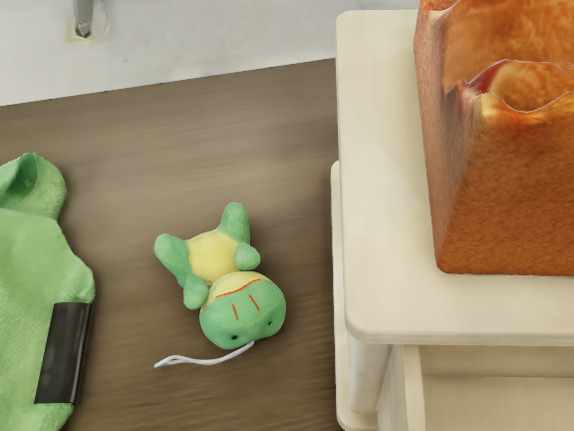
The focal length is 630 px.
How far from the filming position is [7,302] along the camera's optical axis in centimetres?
30.3

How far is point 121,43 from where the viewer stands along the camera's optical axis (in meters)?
1.51

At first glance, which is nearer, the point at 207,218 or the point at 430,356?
the point at 430,356

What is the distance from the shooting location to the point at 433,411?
0.887 ft

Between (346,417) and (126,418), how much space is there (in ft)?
0.33

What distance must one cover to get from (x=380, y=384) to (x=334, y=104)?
20.2 centimetres

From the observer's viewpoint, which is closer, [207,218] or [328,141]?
[207,218]

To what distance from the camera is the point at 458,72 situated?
0.19 meters

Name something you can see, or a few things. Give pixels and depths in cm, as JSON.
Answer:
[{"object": "green doll", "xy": [244, 299], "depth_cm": 28.4}]

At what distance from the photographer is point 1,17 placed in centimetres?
157.4

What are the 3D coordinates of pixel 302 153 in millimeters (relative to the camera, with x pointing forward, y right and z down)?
(374, 9, -37)

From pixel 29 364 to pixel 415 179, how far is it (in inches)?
7.83

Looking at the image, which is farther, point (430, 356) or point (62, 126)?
point (62, 126)

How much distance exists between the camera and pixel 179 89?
0.41m

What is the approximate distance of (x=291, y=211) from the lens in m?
0.35

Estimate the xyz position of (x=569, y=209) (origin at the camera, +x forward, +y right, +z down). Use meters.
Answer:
(0.166, 0.073, -0.002)

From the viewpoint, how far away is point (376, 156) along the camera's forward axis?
0.23 metres

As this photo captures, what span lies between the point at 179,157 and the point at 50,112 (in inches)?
3.75
